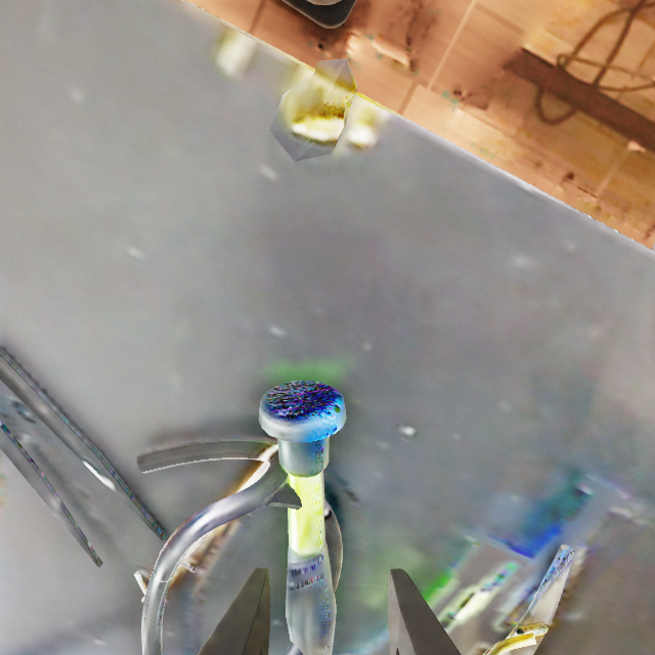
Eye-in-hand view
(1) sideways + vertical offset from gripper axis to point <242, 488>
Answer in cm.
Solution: 2.0 left, 1.5 up
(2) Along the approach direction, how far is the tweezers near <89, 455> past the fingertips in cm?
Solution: 1.5
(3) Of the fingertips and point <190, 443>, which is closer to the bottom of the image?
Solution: The fingertips
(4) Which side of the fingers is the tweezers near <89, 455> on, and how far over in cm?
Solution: 5.5 left
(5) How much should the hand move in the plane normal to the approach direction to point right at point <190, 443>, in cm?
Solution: 3.1 left, 2.8 up
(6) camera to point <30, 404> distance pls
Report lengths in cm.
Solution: 12.4
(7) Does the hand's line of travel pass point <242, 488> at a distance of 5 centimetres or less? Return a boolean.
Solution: True
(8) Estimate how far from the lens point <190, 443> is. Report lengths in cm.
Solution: 12.7
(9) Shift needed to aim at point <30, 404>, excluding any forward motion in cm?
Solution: 6.6 left, 3.8 up
